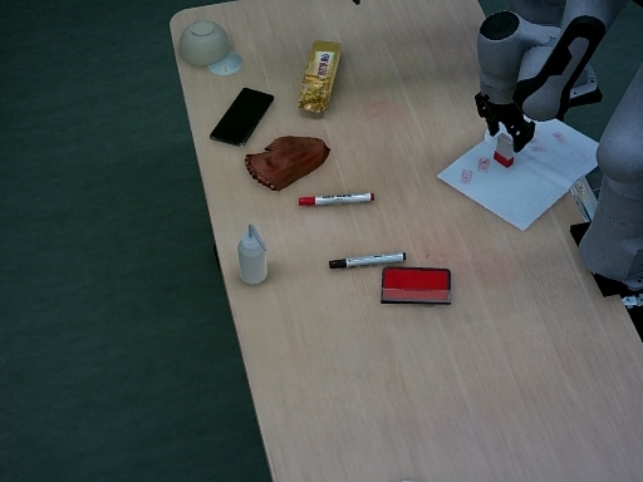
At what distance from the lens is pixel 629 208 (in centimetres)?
238.6

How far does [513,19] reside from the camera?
7.854ft

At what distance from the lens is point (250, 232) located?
8.024ft

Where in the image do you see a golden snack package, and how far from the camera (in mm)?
[315,68], 2855 mm

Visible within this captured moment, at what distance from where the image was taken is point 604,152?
2239 mm

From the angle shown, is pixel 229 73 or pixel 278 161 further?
pixel 229 73

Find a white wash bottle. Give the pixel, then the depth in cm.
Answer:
(258, 269), 249.2 cm

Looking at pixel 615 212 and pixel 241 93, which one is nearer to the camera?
pixel 615 212

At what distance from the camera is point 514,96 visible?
238.9 centimetres

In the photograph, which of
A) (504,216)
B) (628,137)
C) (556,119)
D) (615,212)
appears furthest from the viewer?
(556,119)

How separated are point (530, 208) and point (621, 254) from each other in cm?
24.3

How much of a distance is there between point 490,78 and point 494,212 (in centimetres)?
29.6

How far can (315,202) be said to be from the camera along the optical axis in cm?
264.7

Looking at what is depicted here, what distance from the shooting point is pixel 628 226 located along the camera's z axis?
2419mm

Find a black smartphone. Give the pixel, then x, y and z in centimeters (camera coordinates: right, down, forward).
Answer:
[226, 132], at (-19.5, -22.4, 278.2)

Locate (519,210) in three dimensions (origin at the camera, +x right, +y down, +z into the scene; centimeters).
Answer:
(38.7, -6.0, 264.3)

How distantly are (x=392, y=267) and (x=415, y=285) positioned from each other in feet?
0.195

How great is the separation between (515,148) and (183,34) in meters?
0.782

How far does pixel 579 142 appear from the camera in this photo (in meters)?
2.766

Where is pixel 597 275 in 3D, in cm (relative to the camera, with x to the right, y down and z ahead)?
(51.3, 6.4, 251.3)

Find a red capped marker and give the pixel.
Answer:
[368, 197]
